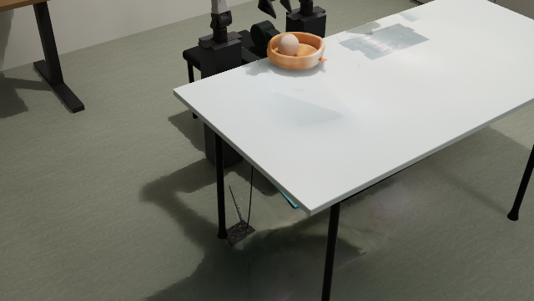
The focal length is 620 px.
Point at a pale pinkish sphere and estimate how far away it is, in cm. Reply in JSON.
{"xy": [290, 43], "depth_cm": 237.6}
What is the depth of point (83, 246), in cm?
269.9
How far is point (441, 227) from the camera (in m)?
2.823
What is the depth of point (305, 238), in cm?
275.2
